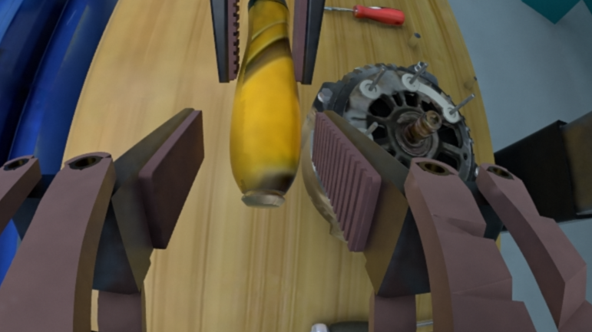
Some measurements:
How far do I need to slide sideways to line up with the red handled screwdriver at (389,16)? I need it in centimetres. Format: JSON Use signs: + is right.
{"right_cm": 19}
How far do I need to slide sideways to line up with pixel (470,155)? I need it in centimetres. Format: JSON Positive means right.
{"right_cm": 17}
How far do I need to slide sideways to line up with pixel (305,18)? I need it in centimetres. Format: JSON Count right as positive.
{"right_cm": 2}
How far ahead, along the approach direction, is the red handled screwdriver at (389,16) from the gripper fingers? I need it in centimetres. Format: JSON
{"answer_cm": 32}
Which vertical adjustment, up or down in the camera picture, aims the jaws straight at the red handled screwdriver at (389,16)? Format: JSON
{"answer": "up"}
